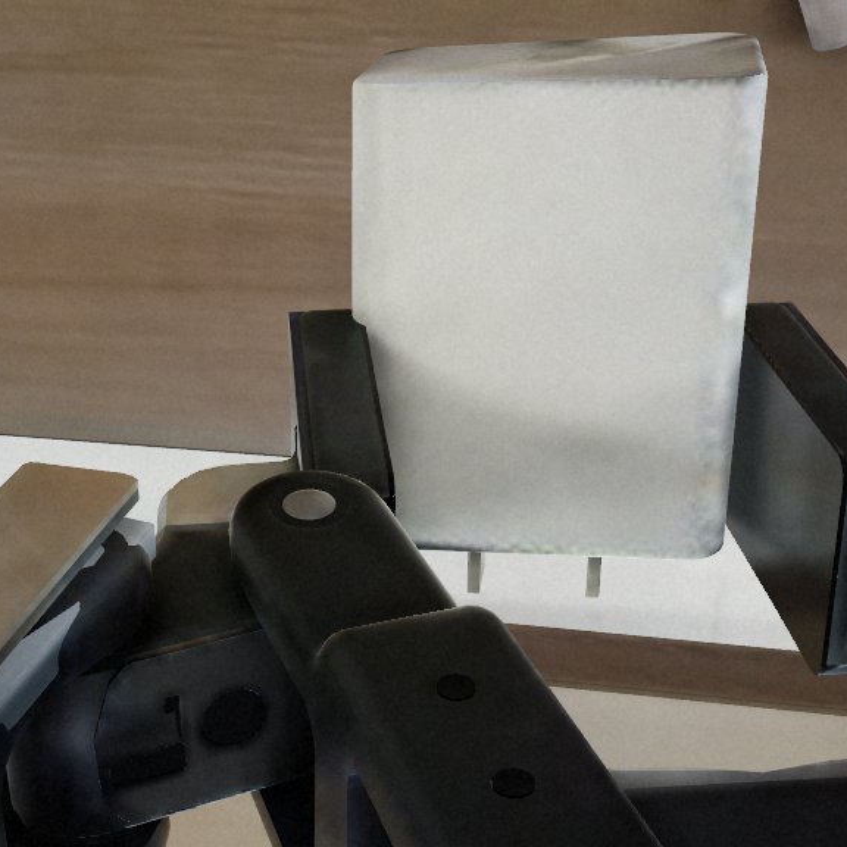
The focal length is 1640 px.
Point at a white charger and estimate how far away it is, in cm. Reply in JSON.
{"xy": [497, 390], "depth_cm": 15.8}
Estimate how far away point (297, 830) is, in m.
0.125
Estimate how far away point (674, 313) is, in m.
0.152
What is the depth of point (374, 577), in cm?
11.5
